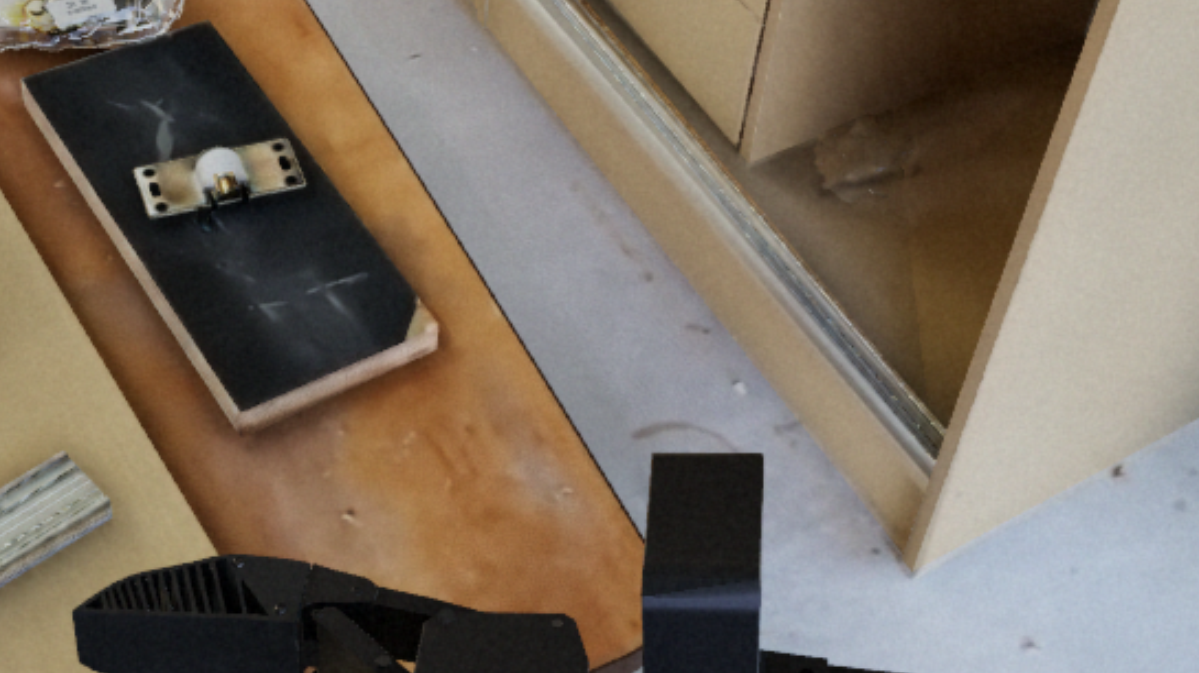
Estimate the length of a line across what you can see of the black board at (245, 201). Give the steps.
Real size: about 10.6 cm
Edge pixels: (135, 274), (313, 158)
Size in pixels = sqrt((313 - 135)^2 + (274 - 158)^2) = 212 px
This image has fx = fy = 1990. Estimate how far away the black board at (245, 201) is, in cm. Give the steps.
Distance = focal length * real size / size in pixels = 1990 * 10.6 / 212 = 99.5 cm
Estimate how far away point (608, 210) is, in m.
2.090
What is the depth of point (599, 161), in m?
2.127
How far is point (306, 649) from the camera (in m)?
0.563
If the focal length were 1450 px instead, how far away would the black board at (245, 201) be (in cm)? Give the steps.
Distance = focal length * real size / size in pixels = 1450 * 10.6 / 212 = 72.5 cm
